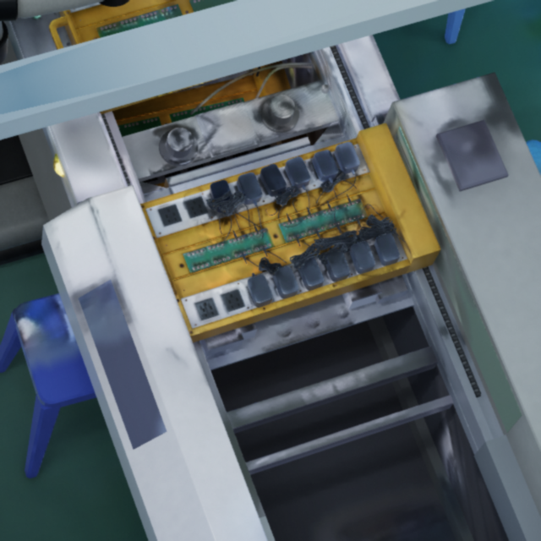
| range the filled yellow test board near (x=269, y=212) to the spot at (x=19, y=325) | 0.62 meters |
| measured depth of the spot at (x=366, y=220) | 4.47 meters |
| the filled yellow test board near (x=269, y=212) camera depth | 4.44 meters |
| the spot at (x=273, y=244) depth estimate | 4.41 meters |
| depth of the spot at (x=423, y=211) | 4.44 meters |
